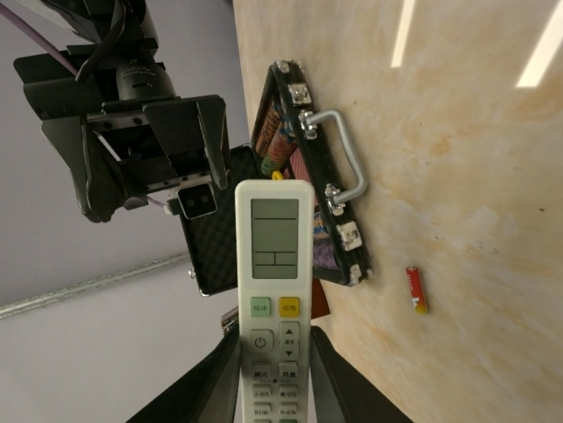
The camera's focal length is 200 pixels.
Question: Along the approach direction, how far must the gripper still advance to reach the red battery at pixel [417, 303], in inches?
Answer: 2.8 in

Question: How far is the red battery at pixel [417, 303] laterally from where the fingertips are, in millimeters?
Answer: 129 mm to the right

